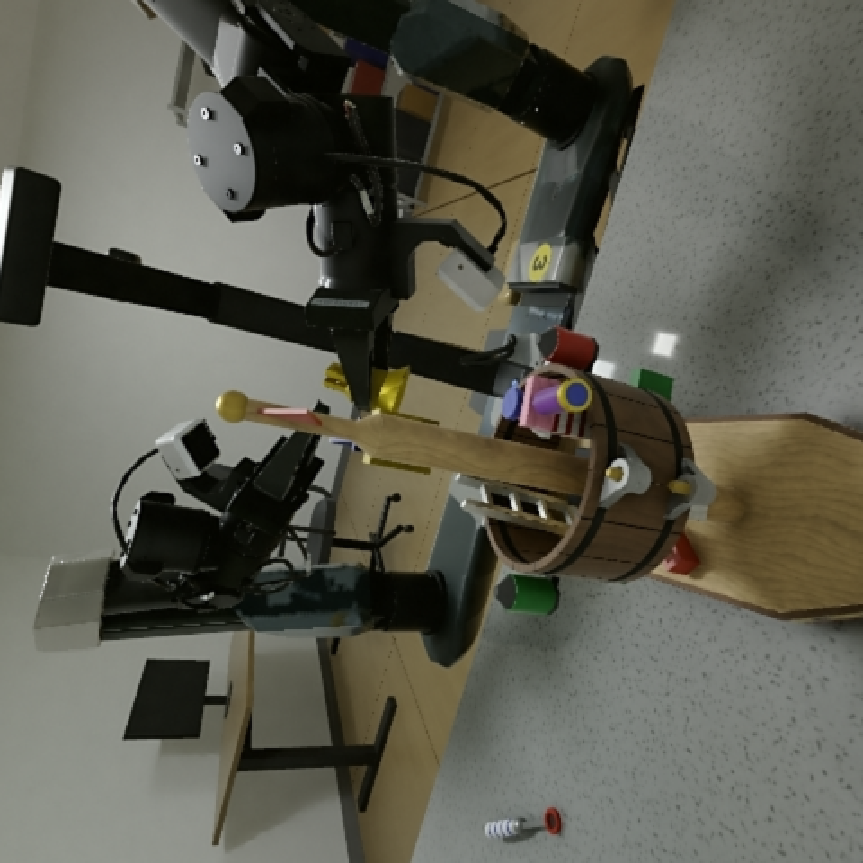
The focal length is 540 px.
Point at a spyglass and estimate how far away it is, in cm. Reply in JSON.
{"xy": [578, 400], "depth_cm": 19.6}
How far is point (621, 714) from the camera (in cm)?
40.5
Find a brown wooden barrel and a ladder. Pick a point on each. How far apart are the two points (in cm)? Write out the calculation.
Brown wooden barrel: pixel (640, 527), depth ≈ 23.8 cm
Ladder: pixel (480, 507), depth ≈ 27.0 cm
Gap across the image ≈ 6.9 cm
Depth gap = 27.0 - 23.8 = 3.2 cm
Straight-line distance = sqrt(gap across the image^2 + depth gap^2) = sqrt(6.9^2 + 3.2^2) = 7.6 cm
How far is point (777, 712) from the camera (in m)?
0.301
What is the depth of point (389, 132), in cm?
34.0
